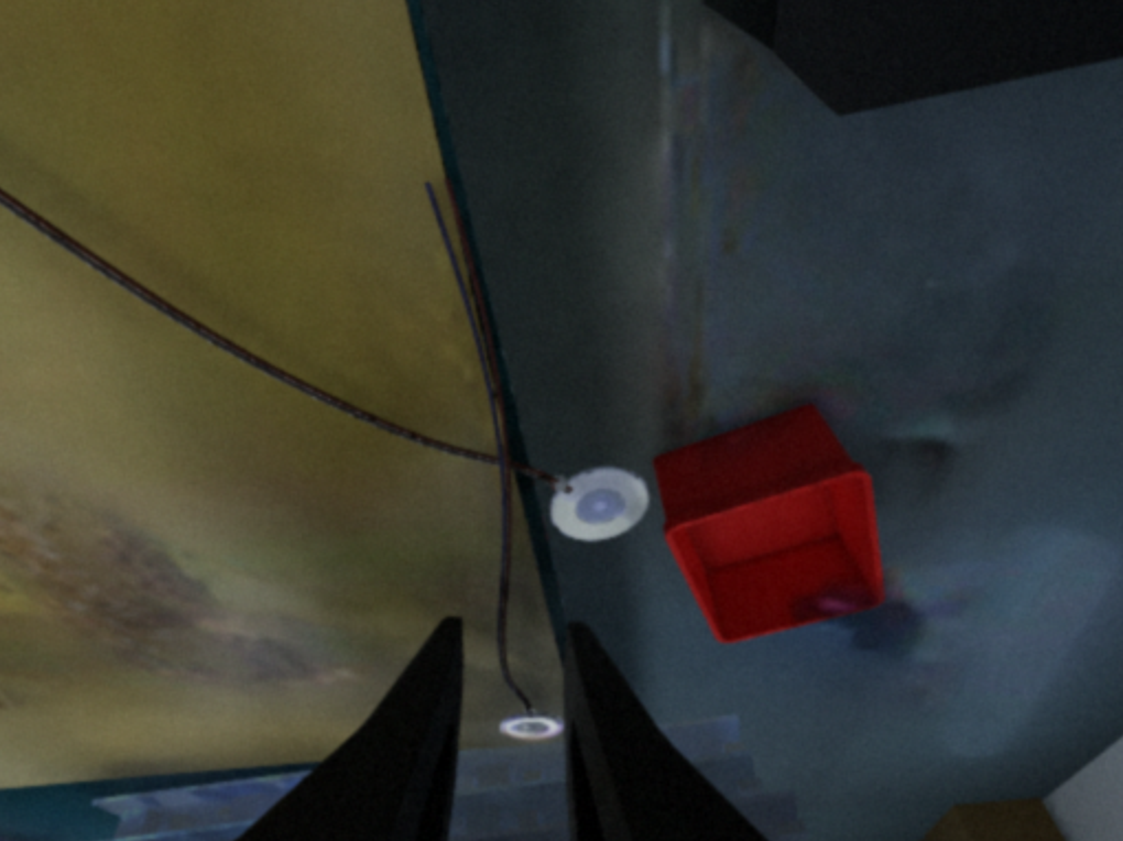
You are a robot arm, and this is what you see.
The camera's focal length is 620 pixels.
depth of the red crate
132.5 centimeters
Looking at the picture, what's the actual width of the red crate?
32.3 centimeters
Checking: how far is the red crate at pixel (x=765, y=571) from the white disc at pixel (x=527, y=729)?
131.1 centimeters
